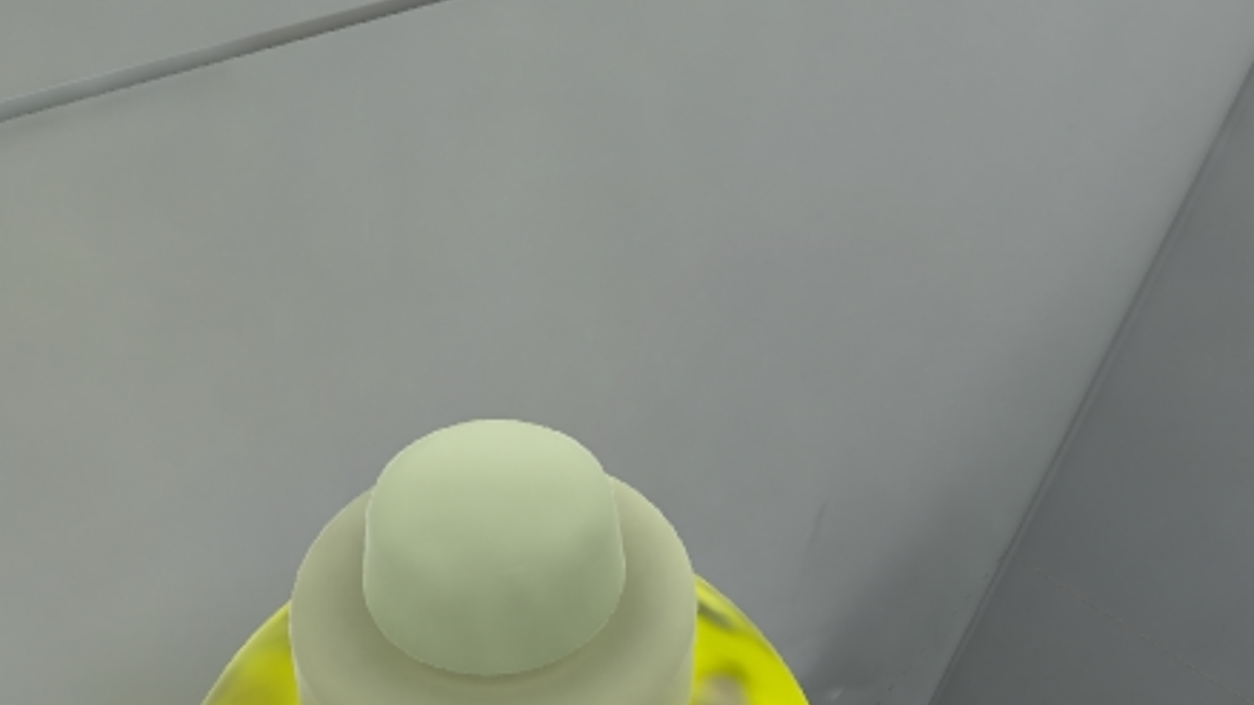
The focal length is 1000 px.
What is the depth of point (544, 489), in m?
0.064
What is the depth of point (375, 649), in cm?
6.5
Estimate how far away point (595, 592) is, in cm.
6.3
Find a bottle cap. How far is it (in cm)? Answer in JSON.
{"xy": [524, 566], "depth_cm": 5.9}
